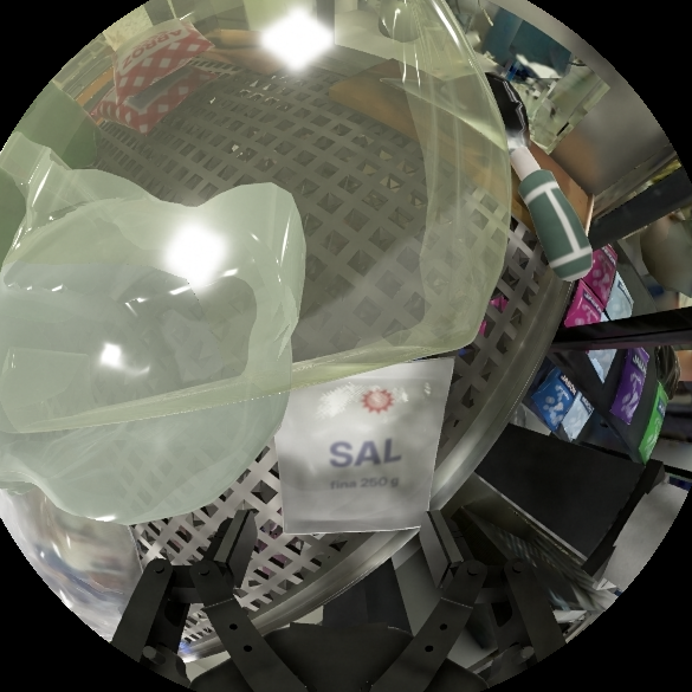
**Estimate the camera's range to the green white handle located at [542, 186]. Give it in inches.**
4.6 inches

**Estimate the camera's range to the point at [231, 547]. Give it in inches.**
3.2 inches

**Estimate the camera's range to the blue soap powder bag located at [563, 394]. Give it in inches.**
33.5 inches

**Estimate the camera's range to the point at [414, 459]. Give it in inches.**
4.8 inches

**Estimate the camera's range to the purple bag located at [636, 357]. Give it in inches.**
17.7 inches

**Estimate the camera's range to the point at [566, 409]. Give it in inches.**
33.8 inches

